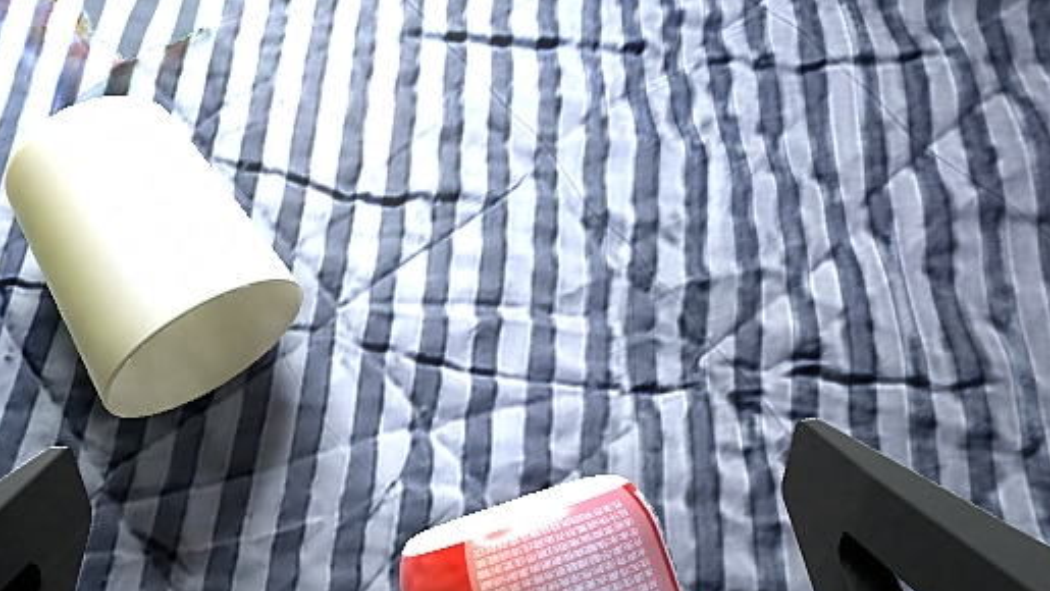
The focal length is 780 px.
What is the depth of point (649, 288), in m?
0.32
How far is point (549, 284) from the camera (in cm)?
31.7
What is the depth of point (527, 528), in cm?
20.9
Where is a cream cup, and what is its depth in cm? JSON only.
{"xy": [88, 182], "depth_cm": 25.4}
